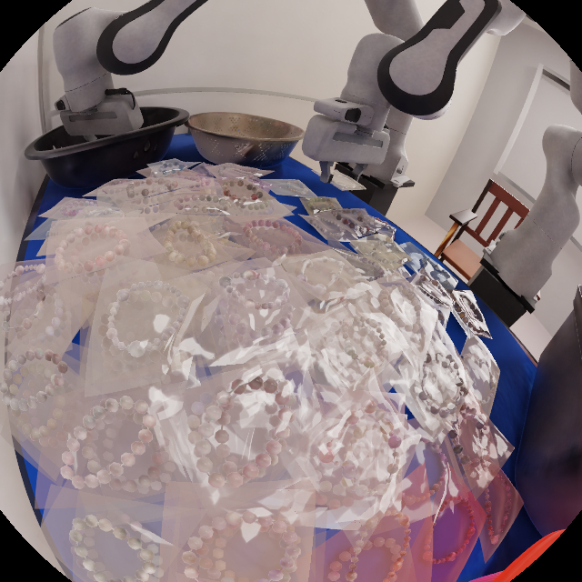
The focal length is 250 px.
Looking at this photo, what's the depth of the spot at pixel (527, 416)? 18.1 centimetres.
What distance is the bagged pink bead bracelet seen at (120, 243) from the camera at? 15.5 centimetres.
What distance is the spot at pixel (382, 157) from the camera at? 44.0 centimetres.
Could you estimate how far the spot at pixel (388, 32) is from the camera? 29.5 centimetres.
